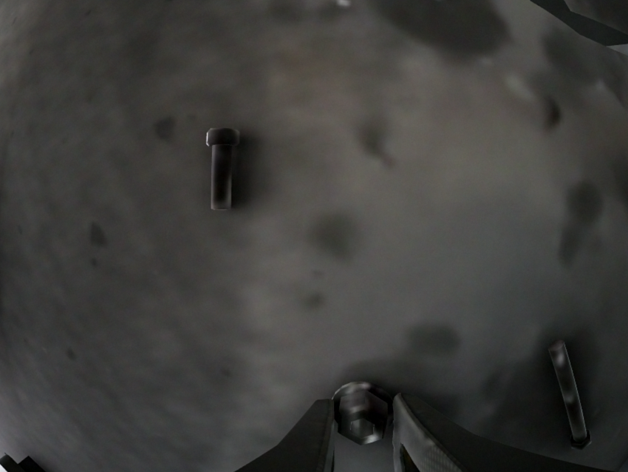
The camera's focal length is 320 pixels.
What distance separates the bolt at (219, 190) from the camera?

7.7 centimetres, roughly.

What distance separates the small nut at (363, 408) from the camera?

7.4 centimetres, roughly.

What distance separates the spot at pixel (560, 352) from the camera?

7.1 centimetres, roughly.

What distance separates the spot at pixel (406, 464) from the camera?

6.4 centimetres, roughly.

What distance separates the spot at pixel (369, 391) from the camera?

8.0 centimetres, roughly.

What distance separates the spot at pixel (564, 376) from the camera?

7.2 centimetres, roughly.

